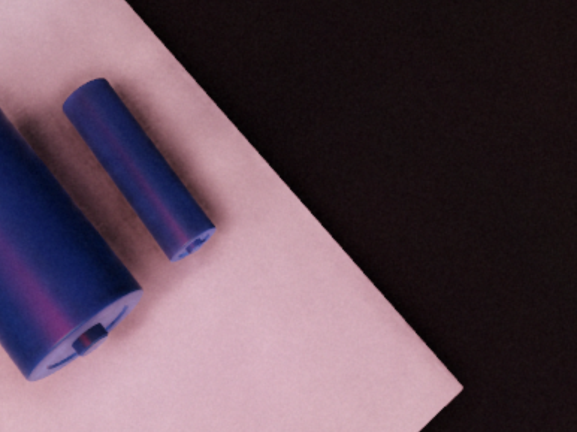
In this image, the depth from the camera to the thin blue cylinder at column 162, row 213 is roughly 0.251 metres.
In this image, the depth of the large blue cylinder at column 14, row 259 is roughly 0.219 metres.
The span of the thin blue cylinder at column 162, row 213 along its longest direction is 0.052 metres.
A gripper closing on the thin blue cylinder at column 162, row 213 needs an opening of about 0.014 metres.
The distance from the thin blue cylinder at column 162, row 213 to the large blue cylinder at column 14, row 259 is 0.045 metres.
